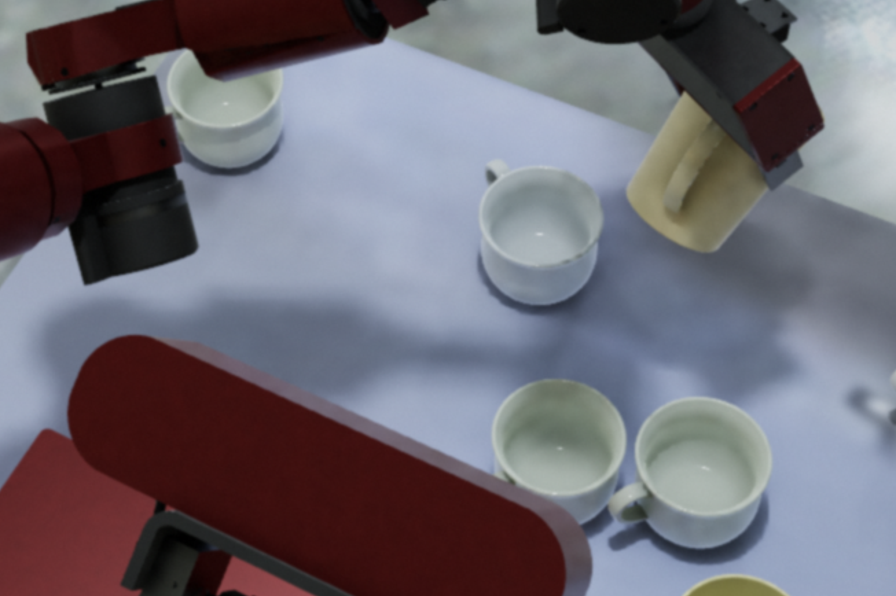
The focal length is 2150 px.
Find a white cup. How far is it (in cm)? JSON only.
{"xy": [549, 238], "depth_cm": 151.8}
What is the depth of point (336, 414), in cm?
62.4
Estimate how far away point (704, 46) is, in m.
1.174
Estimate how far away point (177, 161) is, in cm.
119.0
